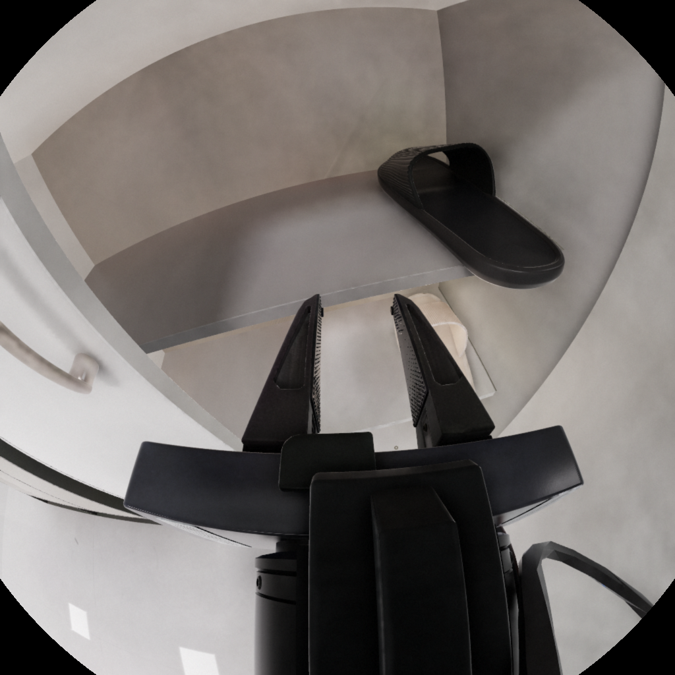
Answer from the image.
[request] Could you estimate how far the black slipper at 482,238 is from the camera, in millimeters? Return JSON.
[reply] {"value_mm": 183}
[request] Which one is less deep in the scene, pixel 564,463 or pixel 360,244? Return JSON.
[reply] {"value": "pixel 564,463"}
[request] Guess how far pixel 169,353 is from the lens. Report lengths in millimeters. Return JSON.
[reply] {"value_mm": 526}
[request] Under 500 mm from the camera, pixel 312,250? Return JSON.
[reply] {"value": true}
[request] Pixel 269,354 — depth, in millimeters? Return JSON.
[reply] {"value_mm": 481}
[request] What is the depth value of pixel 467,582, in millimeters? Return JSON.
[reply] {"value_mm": 24}
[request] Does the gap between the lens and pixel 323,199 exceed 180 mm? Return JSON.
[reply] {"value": true}
